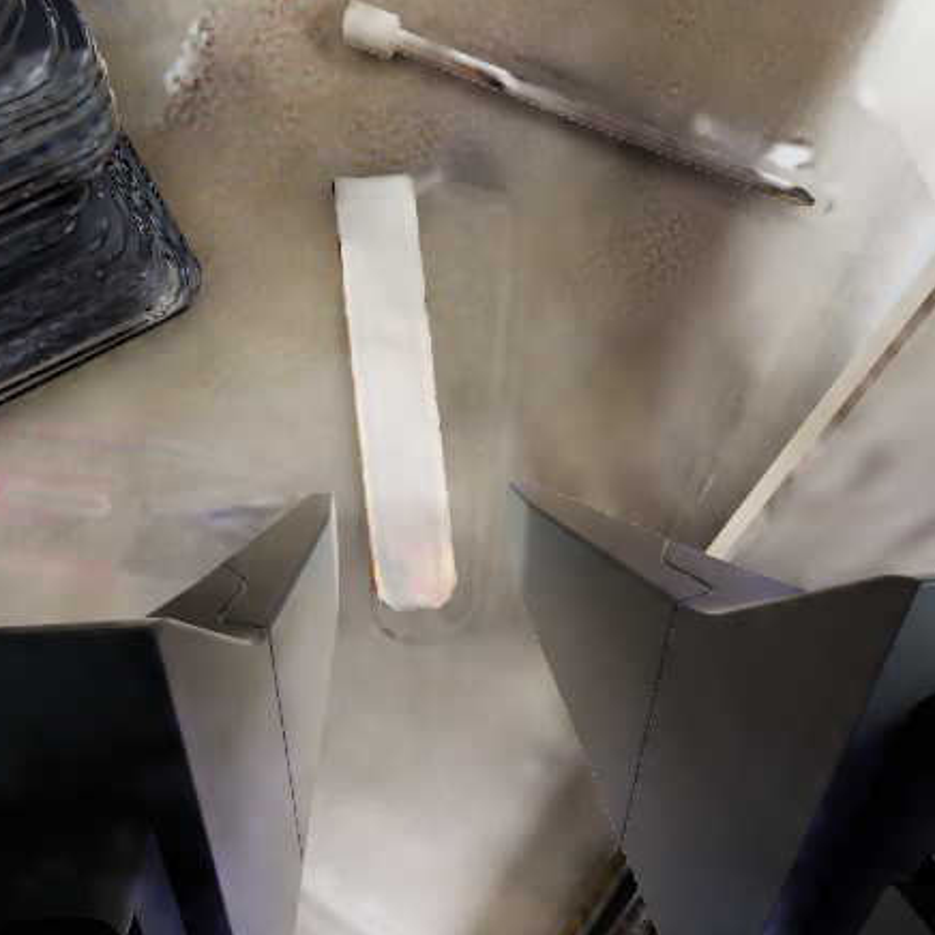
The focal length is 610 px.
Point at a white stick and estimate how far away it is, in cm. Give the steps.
Location: (397, 282)
Edge pixels: (372, 176), (417, 608)
Size in the image = √((417 − 372)² + (608 − 176)²) = 434 px
Physical size ≈ 9.5 cm
Depth = focal length × physical size ÷ size in the image = 610 × 9.5 ÷ 434 = 13.4 cm
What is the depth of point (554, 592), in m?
0.09
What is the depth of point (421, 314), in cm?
13.5
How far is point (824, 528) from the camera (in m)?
0.09
